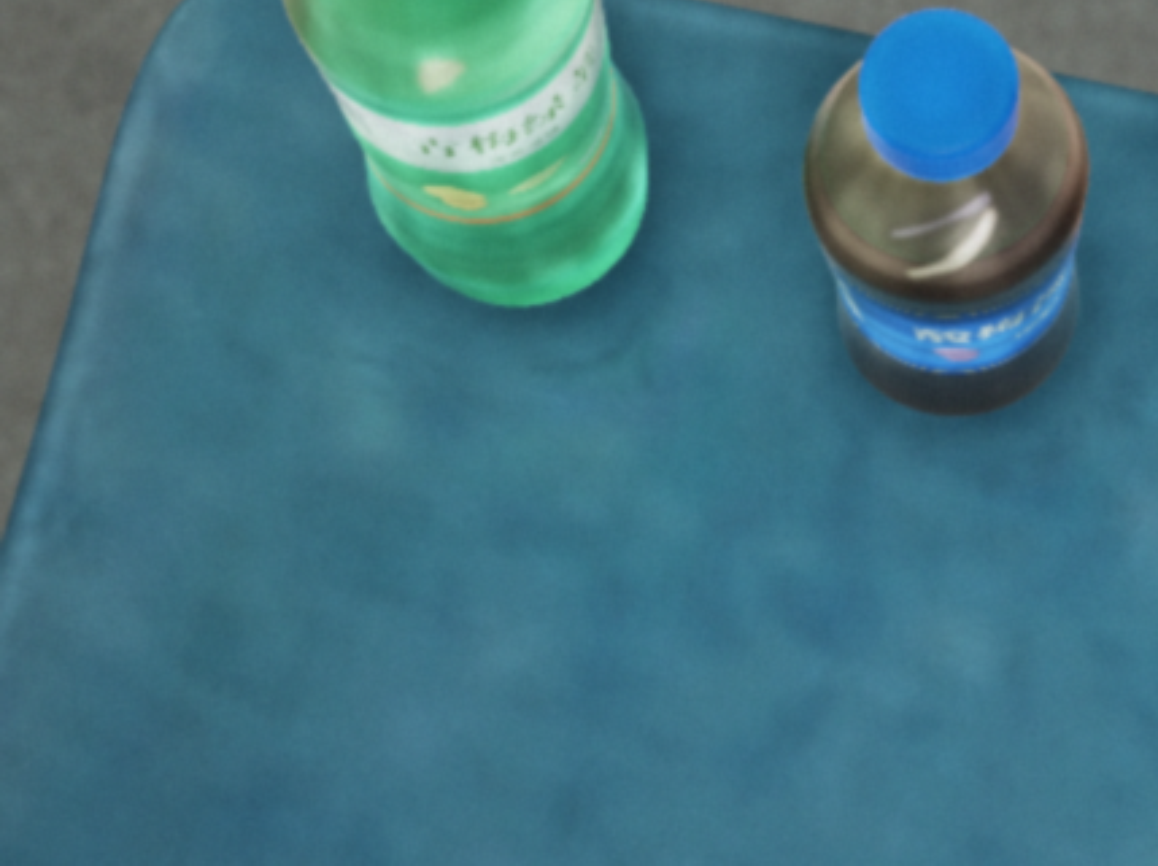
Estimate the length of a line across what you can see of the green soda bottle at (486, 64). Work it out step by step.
True size ≈ 5.5 cm
Opposite edges: (345, 113), (604, 25)
Size in the image = sqrt((604 - 345)^2 + (113 - 25)^2) = 274 px
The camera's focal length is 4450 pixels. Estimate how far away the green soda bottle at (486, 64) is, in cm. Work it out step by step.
Distance from the camera = focal length * true size / size in the image = 4450 * 5.5 / 274 = 89.3 cm
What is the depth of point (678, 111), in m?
1.025
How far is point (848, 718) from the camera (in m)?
0.974
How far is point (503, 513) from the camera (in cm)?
99.1
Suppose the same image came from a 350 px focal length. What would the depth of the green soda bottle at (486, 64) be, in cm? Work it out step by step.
Distance from the camera = focal length * true size / size in the image = 350 * 5.5 / 274 = 7.0 cm
